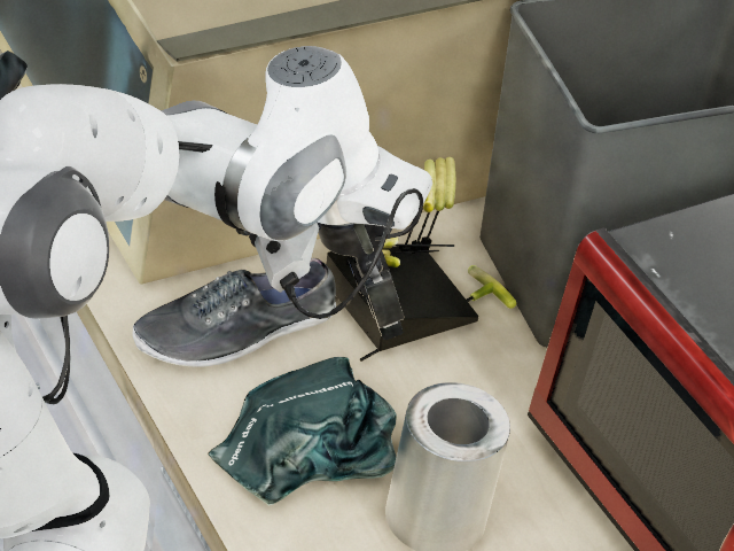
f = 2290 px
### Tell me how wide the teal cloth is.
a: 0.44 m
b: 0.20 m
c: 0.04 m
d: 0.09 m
b

